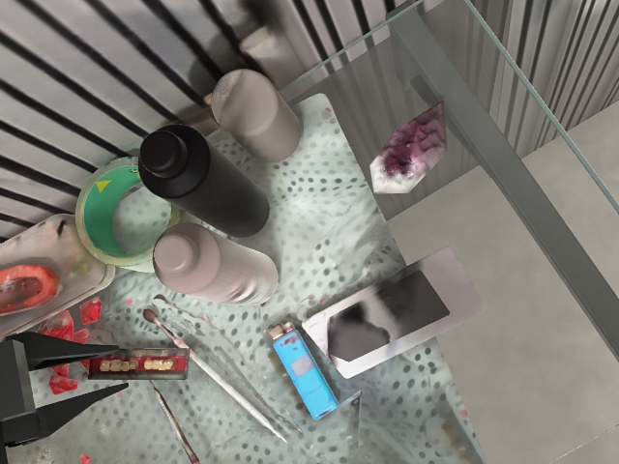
Less than 25 cm between the lens and the plastic bottle at pixel x=195, y=247?
Answer: No.
Compute the depth of the black bottle at pixel x=163, y=154 in camera coordinates.
Answer: 35.9 cm.
What's the distance from my viewpoint to the point at x=545, y=72?
Answer: 88.3 cm.
